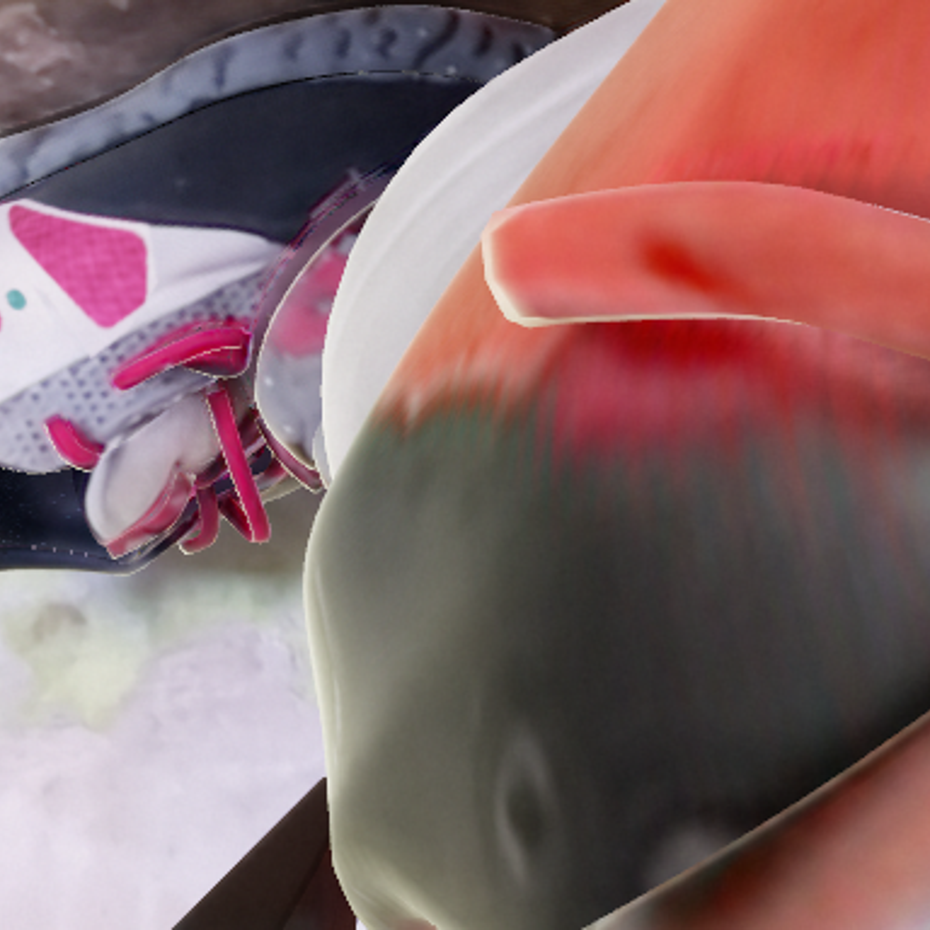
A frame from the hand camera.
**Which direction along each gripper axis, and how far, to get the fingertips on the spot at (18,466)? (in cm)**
You'd move 13.4 centimeters left, 6.2 centimeters down and 17.9 centimeters forward.

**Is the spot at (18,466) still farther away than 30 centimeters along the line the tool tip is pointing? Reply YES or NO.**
NO

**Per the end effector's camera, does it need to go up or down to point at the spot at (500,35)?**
Up.

